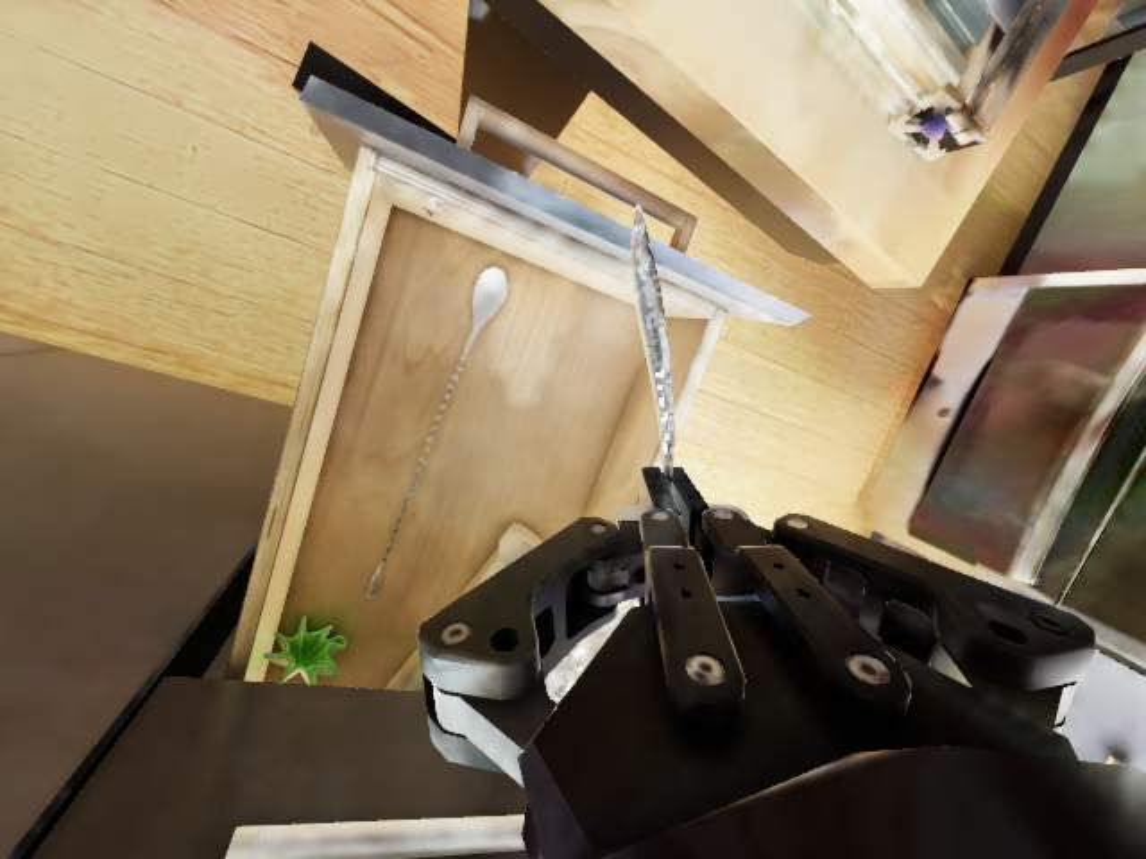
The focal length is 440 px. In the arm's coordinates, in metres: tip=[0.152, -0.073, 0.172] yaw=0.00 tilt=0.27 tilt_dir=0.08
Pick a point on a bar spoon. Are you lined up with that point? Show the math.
Bar spoon: at (491, 289)
Going straight down, the gripper lands at: (535, 384)
Error right in the picture ≈ -0.034 m
Error up in the picture ≈ 0.082 m
Picture right, in the arm's axes = (cos(yaw), sin(yaw)) = (cos(0.00), sin(0.00)) = (1.000, 0.000)
Picture up, in the arm's axes = (-sin(yaw), cos(yaw)) = (0.000, 1.000)
Move = error right · picture right + error up · picture up = -0.034 · (1.000, 0.000) + 0.082 · (0.000, 1.000) = (-0.034, 0.082) m
New position = tip + move = (0.152, -0.073) + (-0.034, 0.082) = (0.118, 0.009) m
Length of the move = √((-0.034)² + 0.082²) = 0.089 m
Lined up (within 0.02 m)? 0.089 ≥ 0.02, so no
